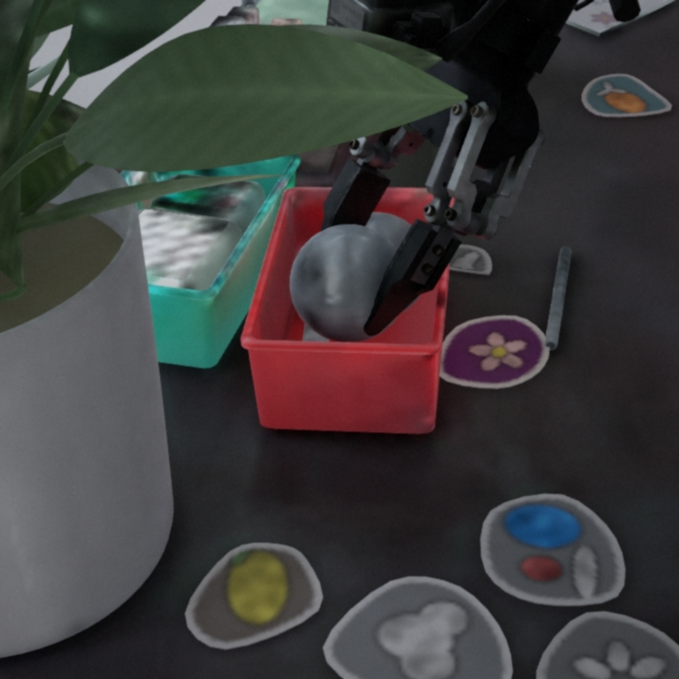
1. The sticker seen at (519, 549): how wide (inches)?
2.3
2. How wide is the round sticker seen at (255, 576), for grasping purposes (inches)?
2.3
